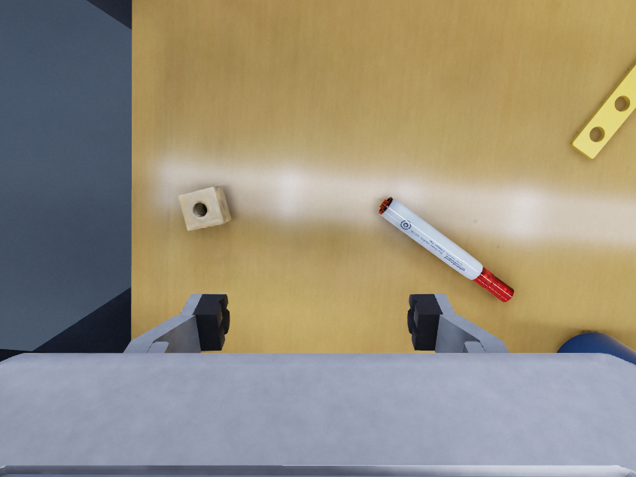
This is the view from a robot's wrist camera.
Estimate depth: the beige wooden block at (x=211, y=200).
Around 321 mm.
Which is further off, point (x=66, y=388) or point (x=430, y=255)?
Point (x=430, y=255).
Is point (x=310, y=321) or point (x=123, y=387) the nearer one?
Point (x=123, y=387).
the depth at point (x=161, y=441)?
Around 98 mm.
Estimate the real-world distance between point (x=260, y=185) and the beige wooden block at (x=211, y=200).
Around 45 mm.
